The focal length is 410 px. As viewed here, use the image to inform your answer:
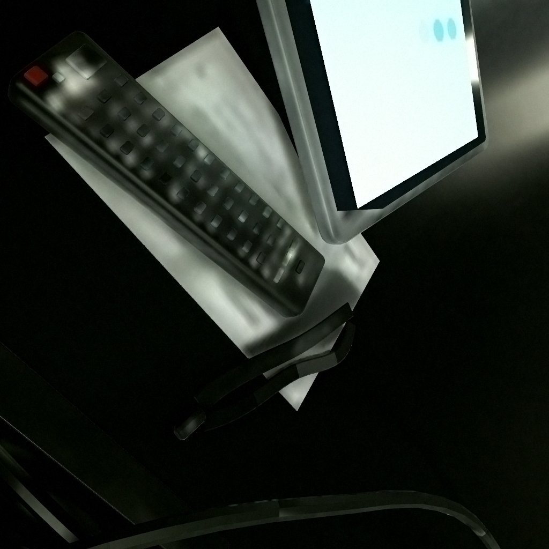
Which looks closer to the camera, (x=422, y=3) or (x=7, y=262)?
(x=7, y=262)

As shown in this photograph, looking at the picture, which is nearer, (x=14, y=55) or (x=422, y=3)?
(x=14, y=55)

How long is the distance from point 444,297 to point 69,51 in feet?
1.083

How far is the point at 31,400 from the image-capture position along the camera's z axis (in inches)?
6.27

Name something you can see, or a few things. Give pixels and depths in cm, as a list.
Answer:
- remote control [276, 268]: 22.5 cm
- thin black strap [196, 416]: 19.4 cm

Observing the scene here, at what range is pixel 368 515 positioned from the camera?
261 millimetres

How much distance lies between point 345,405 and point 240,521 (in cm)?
15.0

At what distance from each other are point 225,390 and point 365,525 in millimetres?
137

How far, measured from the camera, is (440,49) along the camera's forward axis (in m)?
0.319

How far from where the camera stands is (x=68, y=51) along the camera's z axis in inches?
6.89

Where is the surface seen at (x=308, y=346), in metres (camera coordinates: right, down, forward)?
(0.021, 0.045, 0.252)

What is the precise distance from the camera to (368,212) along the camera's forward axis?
0.259 meters

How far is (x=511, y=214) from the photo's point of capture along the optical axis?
501 millimetres

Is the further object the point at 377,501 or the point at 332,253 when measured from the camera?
the point at 332,253

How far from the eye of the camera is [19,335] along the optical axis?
162 millimetres

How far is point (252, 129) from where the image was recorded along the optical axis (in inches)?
10.13

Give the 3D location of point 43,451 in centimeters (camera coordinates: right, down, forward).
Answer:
(-9.0, 6.9, 15.9)

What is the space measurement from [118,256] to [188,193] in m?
0.045
